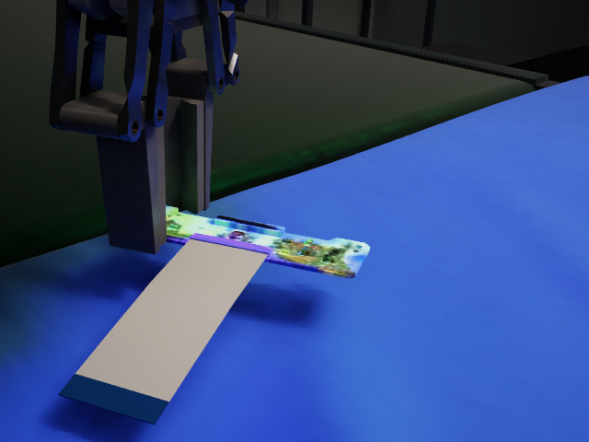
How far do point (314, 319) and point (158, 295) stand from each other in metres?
0.072

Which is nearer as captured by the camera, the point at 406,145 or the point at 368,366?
the point at 368,366

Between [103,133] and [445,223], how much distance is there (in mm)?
229

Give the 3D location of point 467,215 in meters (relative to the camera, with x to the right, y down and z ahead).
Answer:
(0.108, -0.003, 0.417)

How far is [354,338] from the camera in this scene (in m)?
0.292

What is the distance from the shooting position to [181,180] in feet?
1.097

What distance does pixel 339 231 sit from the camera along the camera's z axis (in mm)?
389

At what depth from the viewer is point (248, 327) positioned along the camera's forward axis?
11.76 inches

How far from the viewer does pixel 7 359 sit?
0.268 metres

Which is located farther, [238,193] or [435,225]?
[238,193]

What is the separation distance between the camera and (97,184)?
0.494 meters

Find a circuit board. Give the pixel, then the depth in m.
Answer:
[146,331], 0.254 m

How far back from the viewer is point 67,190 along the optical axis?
18.98 inches

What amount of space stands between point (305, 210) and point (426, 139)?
0.182 m

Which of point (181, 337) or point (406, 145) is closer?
point (181, 337)

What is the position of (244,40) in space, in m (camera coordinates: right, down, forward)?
(-0.077, -0.276, 1.034)

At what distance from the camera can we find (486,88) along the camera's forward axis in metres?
0.824

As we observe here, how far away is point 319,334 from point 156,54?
0.133 metres
